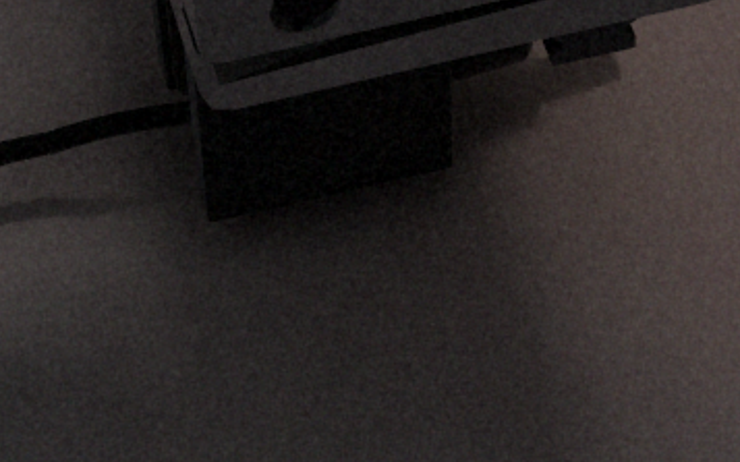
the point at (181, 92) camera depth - 48 cm.
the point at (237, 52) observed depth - 35 cm.
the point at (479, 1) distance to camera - 35 cm.
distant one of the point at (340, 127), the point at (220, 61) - The point at (340, 127).
